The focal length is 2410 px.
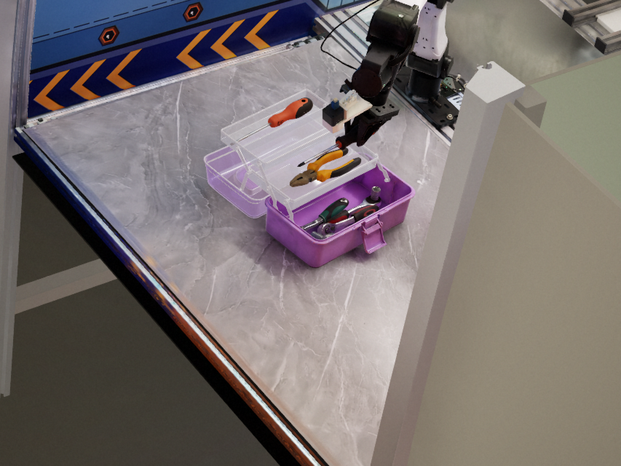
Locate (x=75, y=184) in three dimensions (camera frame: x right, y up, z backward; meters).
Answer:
(-0.443, 0.091, -4.531)

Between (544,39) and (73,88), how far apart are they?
1.028 meters

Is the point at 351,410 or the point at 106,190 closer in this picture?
the point at 351,410

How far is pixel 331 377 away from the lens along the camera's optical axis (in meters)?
4.221

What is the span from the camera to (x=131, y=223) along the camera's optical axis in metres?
4.466

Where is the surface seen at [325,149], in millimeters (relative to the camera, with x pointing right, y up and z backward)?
(28, 154, -4453)

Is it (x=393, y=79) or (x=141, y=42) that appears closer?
(x=393, y=79)

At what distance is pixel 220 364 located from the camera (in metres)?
4.239

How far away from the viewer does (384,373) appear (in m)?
4.248

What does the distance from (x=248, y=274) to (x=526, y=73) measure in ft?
2.997

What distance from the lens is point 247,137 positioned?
451.3 centimetres

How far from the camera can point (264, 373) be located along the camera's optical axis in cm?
421.1

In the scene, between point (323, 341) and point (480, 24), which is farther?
point (480, 24)

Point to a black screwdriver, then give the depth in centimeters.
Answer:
(352, 138), 447.6 centimeters

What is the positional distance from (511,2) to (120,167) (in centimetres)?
105.8

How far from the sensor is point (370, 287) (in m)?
4.418

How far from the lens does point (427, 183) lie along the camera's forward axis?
4677mm

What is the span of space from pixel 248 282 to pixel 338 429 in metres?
0.385
